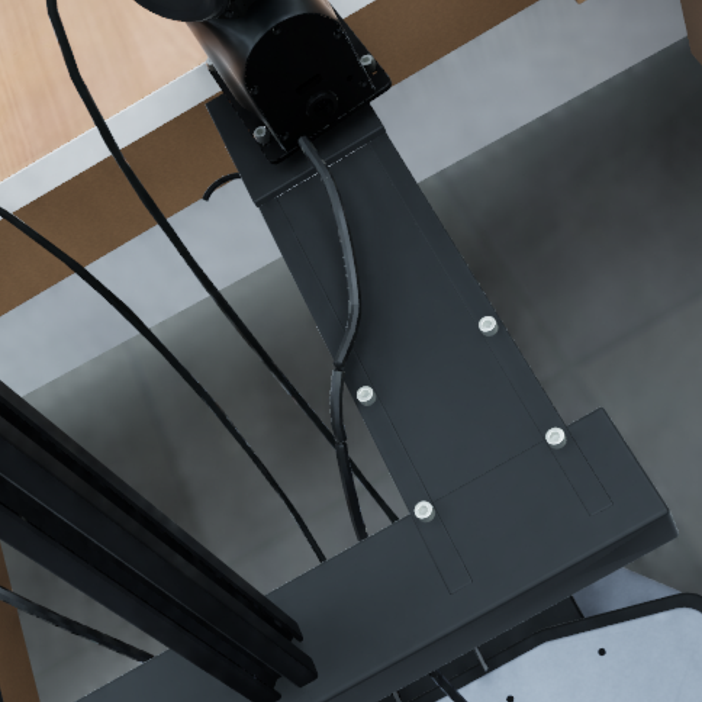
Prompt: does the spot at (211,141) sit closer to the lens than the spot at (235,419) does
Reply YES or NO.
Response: YES.

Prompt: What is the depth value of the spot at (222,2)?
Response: It's 0.63 metres away.

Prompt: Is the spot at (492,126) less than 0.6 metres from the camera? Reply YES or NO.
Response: NO.

